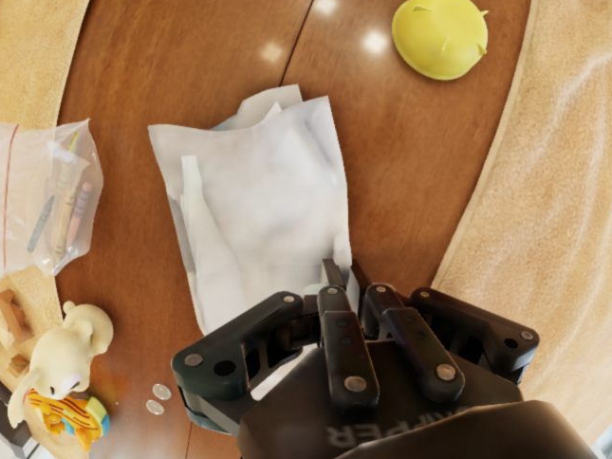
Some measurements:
The camera sees the yellow bowl @ (424, 39) at a depth of 5.1 in.
In this image, the depth of the surface at (604, 271) is roughly 7.2 in.
Going straight from the clear plastic bag @ (12, 220) to the surface at (17, 82) covers 6.0 in.
